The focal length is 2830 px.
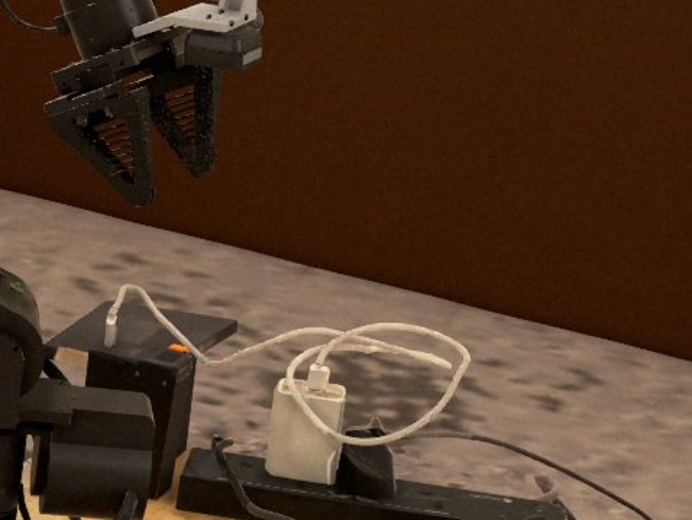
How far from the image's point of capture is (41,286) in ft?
10.351

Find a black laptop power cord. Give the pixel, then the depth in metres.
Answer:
(222, 443), 2.156 metres

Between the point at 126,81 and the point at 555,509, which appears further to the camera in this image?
the point at 126,81

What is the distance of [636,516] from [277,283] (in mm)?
667

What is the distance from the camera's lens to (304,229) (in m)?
3.321

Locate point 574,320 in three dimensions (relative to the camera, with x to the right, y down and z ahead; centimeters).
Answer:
(25.9, 6.9, 322.2)

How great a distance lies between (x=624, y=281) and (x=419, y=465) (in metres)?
0.489

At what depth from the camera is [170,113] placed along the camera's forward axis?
6.305 feet

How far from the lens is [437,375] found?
9.992ft

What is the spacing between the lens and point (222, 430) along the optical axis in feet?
9.268

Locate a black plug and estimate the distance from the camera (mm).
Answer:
(365, 480), 2109 mm

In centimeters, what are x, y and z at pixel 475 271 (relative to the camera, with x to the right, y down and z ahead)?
(14.9, 1.3, 325.3)

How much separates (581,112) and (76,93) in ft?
4.602

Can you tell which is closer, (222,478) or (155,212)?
(222,478)

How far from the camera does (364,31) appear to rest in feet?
10.588

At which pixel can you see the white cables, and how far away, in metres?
(356, 441), 2.068 metres

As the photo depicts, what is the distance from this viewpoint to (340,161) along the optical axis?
328.1cm

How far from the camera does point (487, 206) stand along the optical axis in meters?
3.226

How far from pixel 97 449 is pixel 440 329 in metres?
1.605

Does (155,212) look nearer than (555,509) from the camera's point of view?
No
